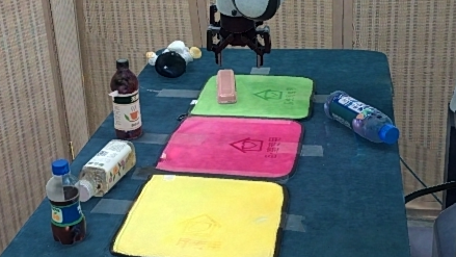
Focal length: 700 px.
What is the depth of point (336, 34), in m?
2.445
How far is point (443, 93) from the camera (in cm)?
244.9
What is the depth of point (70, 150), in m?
2.354
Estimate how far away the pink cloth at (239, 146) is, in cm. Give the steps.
True size ~ 35.4 cm
Edges: (167, 139), (322, 155)
Size in the image = sqrt((322 - 167)**2 + (155 - 139)**2) = 156 px
Distance = focal length * true size / size in the image = 700 * 35.4 / 156 = 158.8 cm
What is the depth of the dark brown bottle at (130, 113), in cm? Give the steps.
True size ~ 17.2 cm
Edges: (111, 80), (147, 143)
Size in the image = sqrt((147 - 111)**2 + (143 - 80)**2) = 73 px
Distance = focal length * true size / size in the image = 700 * 17.2 / 73 = 164.9 cm
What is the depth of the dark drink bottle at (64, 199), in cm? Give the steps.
True size ~ 13.1 cm
Edges: (61, 174), (70, 244)
Size in the image = sqrt((70 - 61)**2 + (244 - 174)**2) = 71 px
Distance = focal length * true size / size in the image = 700 * 13.1 / 71 = 129.2 cm
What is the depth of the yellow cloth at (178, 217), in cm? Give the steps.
True size ~ 40.6 cm
Edges: (94, 208), (305, 231)
Size in the image = sqrt((305 - 94)**2 + (231 - 208)**2) = 212 px
Distance = focal length * true size / size in the image = 700 * 40.6 / 212 = 134.1 cm
